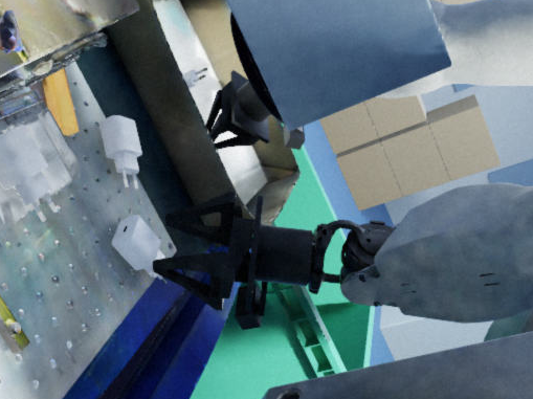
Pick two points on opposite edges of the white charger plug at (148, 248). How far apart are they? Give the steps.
Actual span: about 4.1 cm
Edges: (129, 264), (159, 239)
Span in pixels = sqrt((159 - 129)^2 + (264 - 239)^2) = 39 px
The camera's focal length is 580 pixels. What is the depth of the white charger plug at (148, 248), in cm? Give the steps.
Depth = focal length * actual span / span in pixels = 580 * 4.1 / 39 = 61.0 cm
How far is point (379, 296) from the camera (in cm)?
54.1
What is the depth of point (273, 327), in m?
1.191
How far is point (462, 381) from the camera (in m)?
0.568
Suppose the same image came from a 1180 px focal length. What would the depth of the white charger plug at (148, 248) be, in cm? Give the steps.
Depth = focal length * actual span / span in pixels = 1180 * 4.1 / 39 = 124.1 cm
